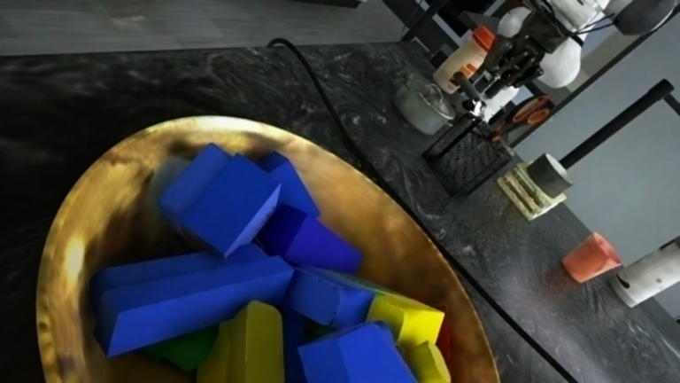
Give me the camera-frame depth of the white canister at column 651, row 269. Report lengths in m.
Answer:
1.060m
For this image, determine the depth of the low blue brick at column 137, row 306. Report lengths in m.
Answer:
0.262m
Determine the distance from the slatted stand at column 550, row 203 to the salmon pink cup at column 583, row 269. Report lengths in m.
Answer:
0.142m
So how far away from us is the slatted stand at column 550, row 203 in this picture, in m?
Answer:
1.007m
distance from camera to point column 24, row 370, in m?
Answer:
0.275m
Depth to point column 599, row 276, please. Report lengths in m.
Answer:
1.114m
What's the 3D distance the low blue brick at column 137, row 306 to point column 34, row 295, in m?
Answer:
0.092m
